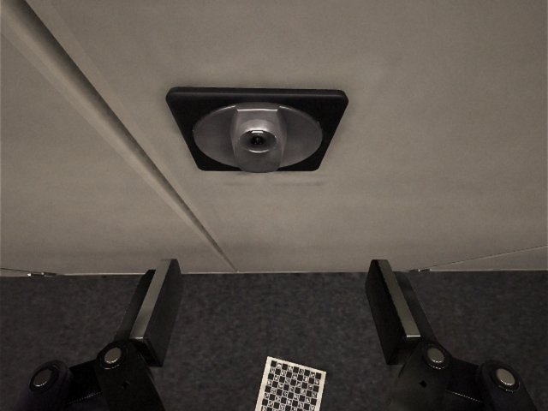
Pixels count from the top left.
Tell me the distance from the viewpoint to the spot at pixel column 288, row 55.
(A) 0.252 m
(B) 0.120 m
(B) 0.120 m
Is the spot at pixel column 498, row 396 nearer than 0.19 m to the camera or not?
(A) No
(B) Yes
(B) Yes
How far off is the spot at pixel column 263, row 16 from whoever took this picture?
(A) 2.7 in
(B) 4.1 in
(B) 4.1 in
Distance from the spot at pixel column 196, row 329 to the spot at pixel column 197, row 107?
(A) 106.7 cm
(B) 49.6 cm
(A) 106.7 cm
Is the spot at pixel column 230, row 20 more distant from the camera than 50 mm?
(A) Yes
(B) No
(A) Yes
